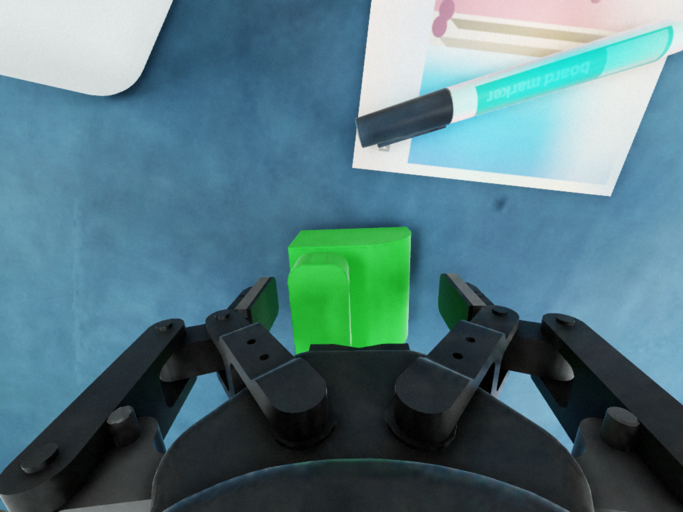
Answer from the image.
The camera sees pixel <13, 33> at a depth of 87 mm.
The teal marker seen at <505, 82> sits 126 mm from the camera.
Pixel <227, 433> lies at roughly 60 mm from the camera.
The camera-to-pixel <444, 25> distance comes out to 134 mm.
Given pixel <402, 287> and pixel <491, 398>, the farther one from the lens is pixel <402, 287>.
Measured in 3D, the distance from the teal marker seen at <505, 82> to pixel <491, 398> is 132 mm.
